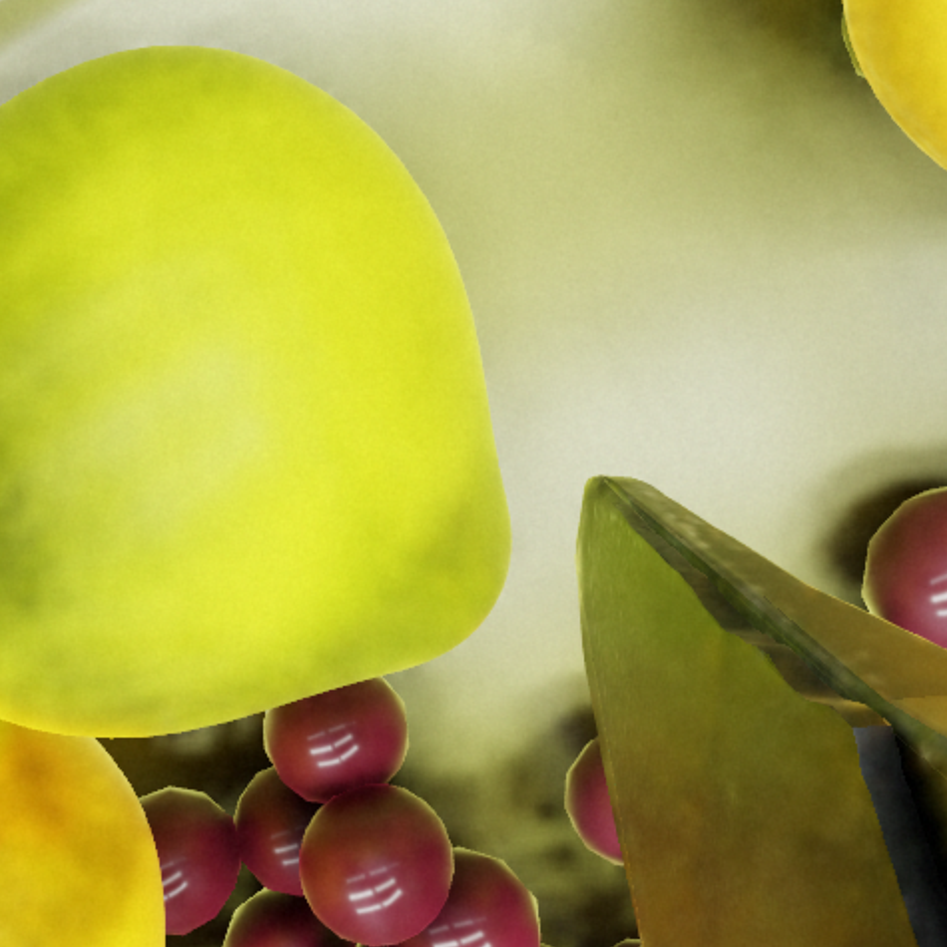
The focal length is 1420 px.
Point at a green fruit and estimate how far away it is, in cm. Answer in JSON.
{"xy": [264, 325], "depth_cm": 11.6}
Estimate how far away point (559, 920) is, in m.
0.234
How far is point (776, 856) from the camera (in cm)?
10.3
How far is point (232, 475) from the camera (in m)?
0.117
